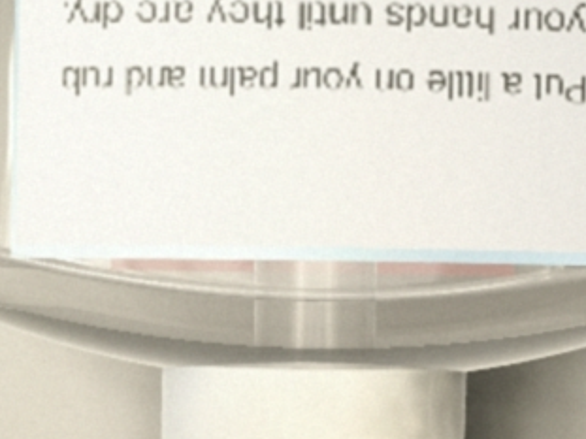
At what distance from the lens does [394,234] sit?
0.10 metres

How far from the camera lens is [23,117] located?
0.10 meters

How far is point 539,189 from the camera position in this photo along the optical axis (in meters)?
0.10

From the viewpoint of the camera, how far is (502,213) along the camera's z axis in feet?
0.34

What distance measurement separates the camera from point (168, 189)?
0.10 metres

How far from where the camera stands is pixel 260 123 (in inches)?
4.06

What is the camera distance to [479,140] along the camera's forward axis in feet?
0.34

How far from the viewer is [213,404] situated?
111mm
